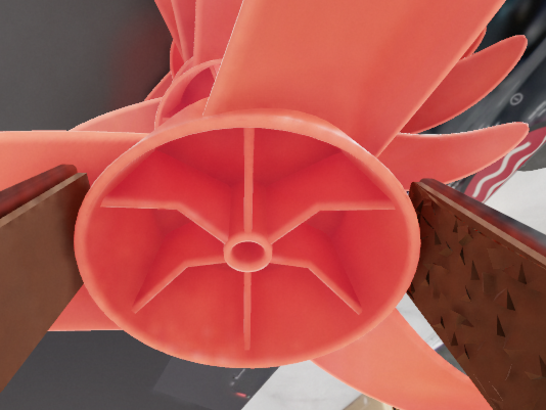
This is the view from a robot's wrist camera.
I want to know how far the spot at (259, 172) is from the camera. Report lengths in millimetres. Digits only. 101
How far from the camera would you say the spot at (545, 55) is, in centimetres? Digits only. 30.2
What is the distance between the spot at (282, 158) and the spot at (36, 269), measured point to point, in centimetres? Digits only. 6.5
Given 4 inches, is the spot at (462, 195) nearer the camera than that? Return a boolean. True
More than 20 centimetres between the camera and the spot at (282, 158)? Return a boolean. False
